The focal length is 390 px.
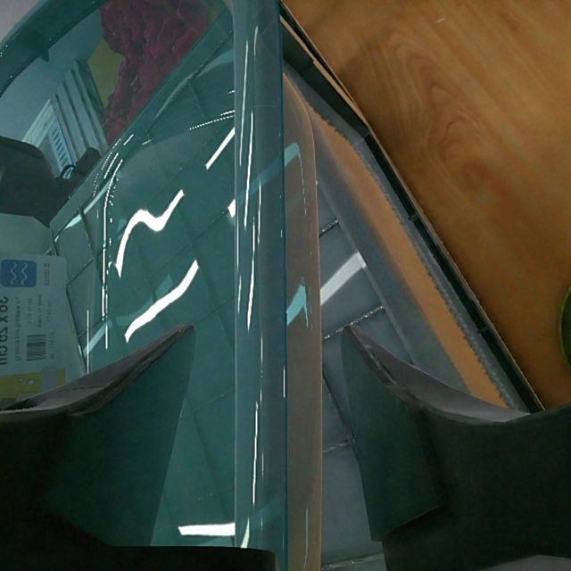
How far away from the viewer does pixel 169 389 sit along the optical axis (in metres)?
0.120

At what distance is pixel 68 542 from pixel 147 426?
3.4cm

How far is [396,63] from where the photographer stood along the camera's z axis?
358 mm

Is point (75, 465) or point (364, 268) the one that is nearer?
point (75, 465)

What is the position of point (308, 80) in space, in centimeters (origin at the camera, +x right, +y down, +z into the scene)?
(1.6, -14.7, 27.7)

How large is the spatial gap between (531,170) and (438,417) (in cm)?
30.2

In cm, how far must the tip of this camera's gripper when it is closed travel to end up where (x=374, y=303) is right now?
6.8

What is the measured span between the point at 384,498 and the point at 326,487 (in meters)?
0.115

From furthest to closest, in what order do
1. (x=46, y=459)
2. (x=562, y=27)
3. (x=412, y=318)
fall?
(x=562, y=27)
(x=412, y=318)
(x=46, y=459)

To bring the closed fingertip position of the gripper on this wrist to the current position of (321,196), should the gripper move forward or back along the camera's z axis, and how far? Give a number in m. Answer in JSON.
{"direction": "forward", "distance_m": 0.065}

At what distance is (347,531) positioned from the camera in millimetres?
191

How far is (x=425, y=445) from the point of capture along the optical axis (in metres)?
0.069

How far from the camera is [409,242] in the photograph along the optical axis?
0.271m

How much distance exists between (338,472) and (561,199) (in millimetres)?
254

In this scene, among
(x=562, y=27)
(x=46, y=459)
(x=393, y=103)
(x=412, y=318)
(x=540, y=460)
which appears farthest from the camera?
(x=393, y=103)

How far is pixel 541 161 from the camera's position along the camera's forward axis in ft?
0.960

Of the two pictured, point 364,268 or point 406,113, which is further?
point 406,113

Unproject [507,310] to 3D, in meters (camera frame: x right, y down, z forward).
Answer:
(0.173, 0.020, 0.300)

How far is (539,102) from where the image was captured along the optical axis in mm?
295

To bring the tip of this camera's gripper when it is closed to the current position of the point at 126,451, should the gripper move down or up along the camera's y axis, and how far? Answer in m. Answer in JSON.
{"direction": "down", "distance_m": 0.026}

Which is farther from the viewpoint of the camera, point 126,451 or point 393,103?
point 393,103

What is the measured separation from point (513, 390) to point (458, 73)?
262 mm

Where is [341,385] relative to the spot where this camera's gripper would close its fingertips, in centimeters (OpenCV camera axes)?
(3.5, 3.8, 5.4)

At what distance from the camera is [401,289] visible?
191mm

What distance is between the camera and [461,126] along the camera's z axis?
32.5 centimetres

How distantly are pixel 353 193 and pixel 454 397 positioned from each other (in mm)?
155

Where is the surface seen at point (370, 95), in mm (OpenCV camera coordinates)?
(82, -183, 371)
